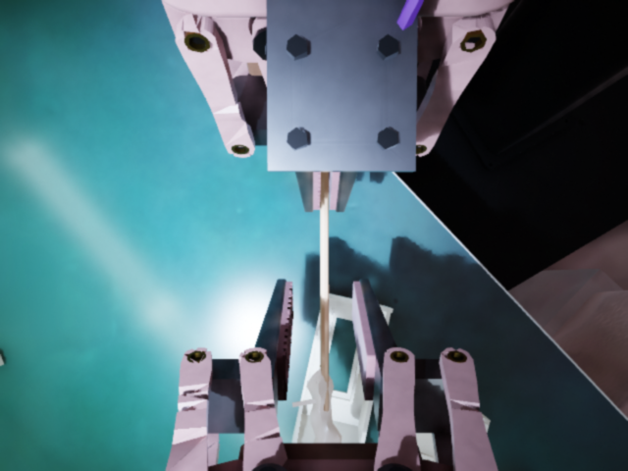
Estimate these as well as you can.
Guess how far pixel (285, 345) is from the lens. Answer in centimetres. 15.5
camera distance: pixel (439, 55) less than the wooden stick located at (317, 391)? yes
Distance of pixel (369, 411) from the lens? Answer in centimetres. 28.7
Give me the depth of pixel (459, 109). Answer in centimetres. 77.7
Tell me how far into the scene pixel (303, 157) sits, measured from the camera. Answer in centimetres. 8.0
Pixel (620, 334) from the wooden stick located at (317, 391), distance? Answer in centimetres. 55.7
